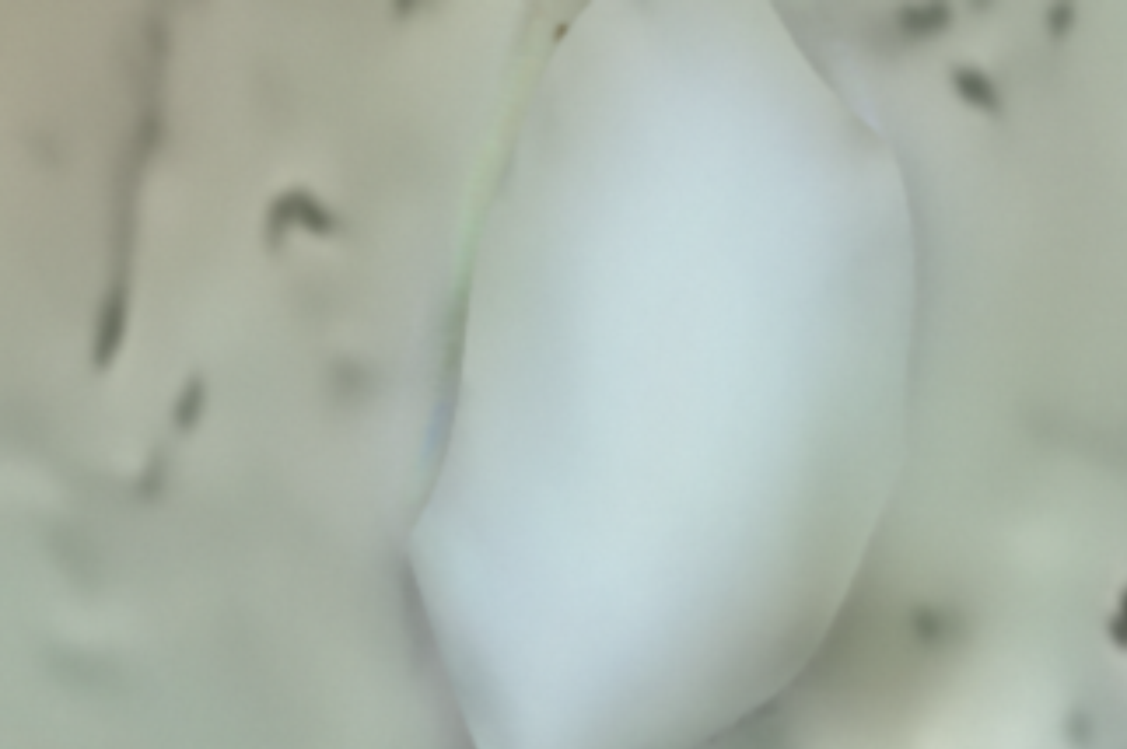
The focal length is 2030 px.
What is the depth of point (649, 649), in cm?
50.9
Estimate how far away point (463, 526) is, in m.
0.520
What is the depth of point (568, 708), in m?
0.500
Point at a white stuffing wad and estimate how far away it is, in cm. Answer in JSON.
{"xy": [572, 621], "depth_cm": 50.5}
